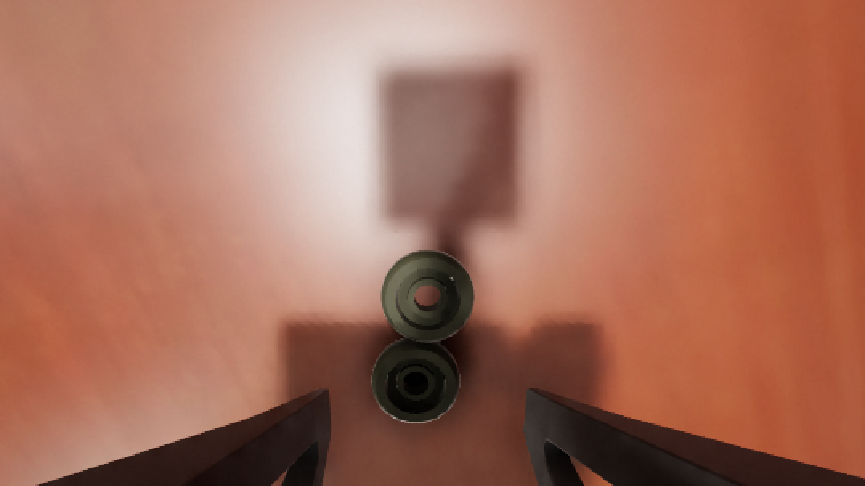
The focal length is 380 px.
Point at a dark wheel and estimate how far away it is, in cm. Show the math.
Position in the image: (387, 371)
Opposite edges: (372, 376), (458, 386)
Span in pixels = √((458 − 372)² + (386 − 376)²) = 87 px
Real span ≈ 2.7 cm
Depth = focal length × real span ÷ span in pixels = 380 × 2.7 ÷ 87 = 11.8 cm
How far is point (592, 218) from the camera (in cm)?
11.3
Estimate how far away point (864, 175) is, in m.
0.11
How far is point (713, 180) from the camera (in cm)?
11.0
